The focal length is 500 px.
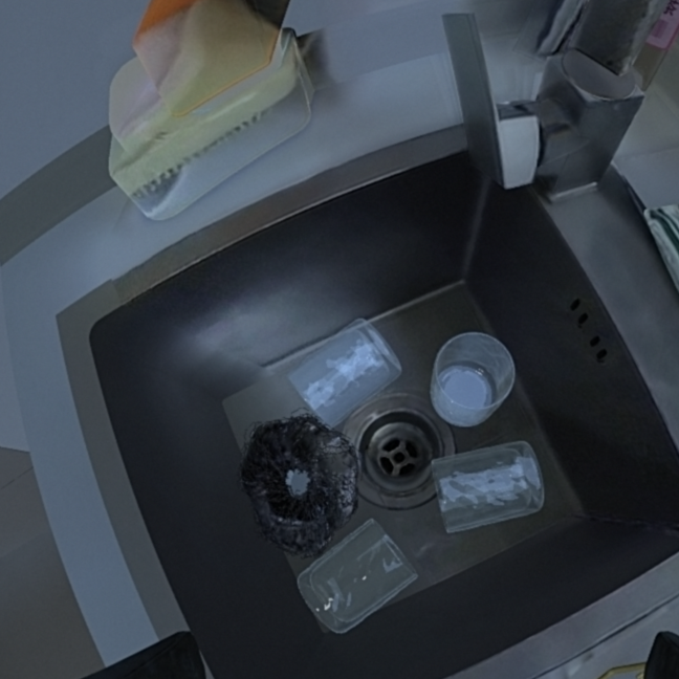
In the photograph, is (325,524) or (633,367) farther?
(325,524)

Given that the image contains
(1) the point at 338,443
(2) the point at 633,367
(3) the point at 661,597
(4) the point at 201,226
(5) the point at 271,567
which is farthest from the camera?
(5) the point at 271,567

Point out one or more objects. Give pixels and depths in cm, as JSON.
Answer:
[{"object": "tap lever handle", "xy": [511, 132], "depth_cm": 25.0}, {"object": "dark steel wool scourer", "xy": [326, 487], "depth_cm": 35.9}, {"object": "orange cream block", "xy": [201, 22], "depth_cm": 22.5}, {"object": "clear glass", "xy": [365, 589], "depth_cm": 38.1}]

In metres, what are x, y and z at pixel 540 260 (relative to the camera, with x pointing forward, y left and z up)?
(0.345, -0.142, 0.062)

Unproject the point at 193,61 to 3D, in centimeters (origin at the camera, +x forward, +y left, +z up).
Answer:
(24.3, 8.2, 15.4)

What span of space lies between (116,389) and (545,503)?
39.4 centimetres

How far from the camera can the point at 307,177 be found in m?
0.343

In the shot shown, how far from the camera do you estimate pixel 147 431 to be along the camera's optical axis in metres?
0.346

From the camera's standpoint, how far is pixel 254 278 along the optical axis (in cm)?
37.5

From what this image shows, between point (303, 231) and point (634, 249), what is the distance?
22.5 centimetres

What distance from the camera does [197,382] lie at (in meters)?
0.469

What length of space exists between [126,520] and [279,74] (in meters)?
0.299

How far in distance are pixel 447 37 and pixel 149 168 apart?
0.192 m

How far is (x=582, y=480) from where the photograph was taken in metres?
0.392

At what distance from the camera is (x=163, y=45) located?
0.732 feet

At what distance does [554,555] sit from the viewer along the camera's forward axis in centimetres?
34.4

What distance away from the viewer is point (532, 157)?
258 mm

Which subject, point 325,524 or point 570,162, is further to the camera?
point 325,524
